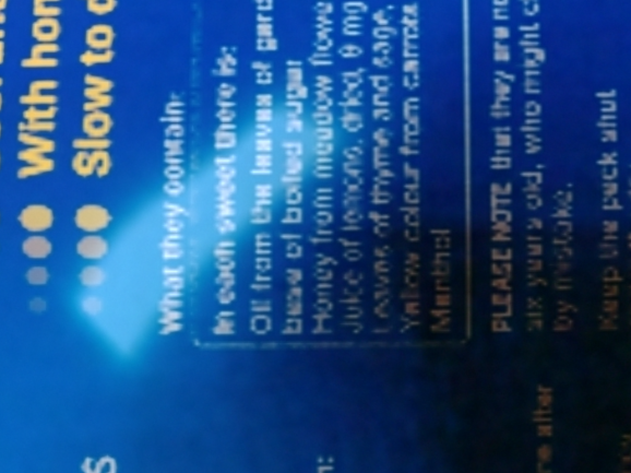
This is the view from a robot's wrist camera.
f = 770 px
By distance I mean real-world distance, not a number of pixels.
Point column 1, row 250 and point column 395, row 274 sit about 3.4 cm from each other.
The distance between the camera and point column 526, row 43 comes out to 6.6 cm.
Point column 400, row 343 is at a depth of 6.6 cm.
